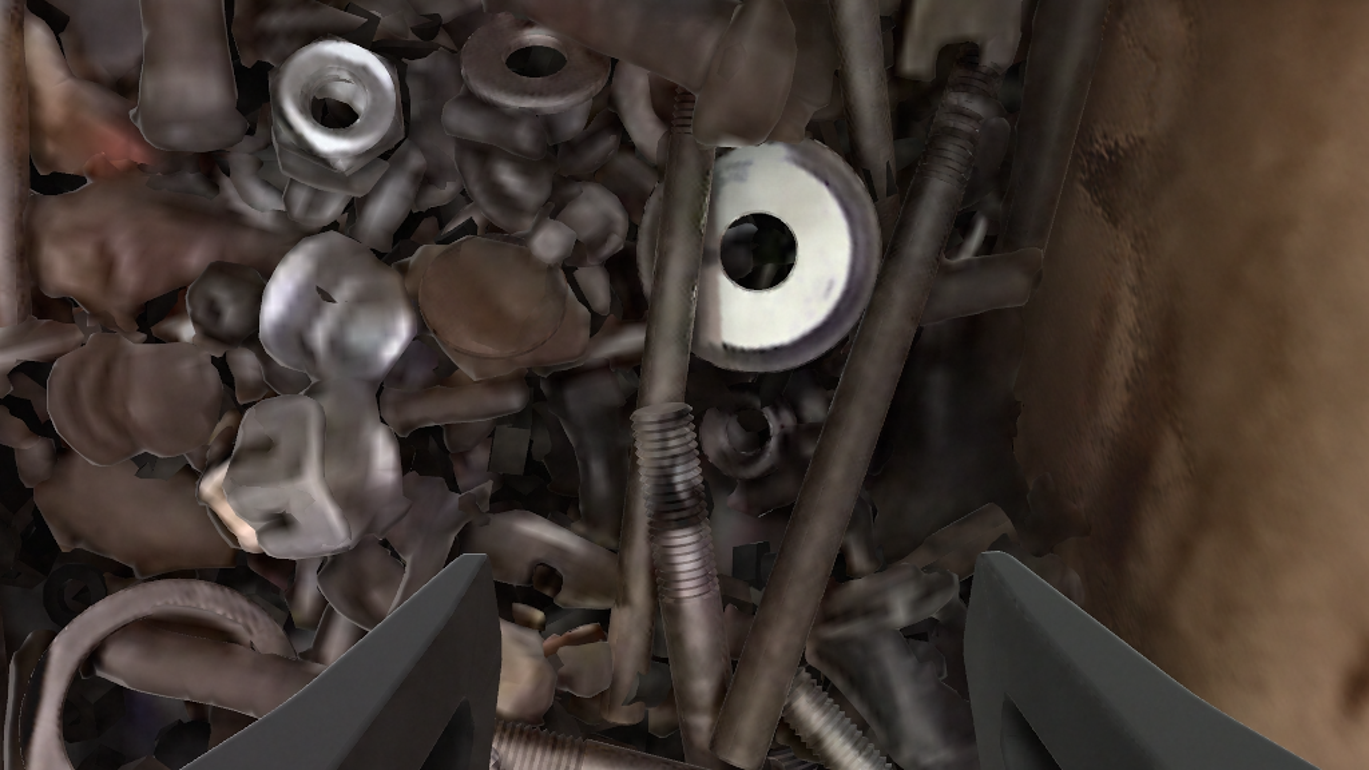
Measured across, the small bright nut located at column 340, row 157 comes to 18 millimetres.
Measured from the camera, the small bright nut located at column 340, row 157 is 150 millimetres away.
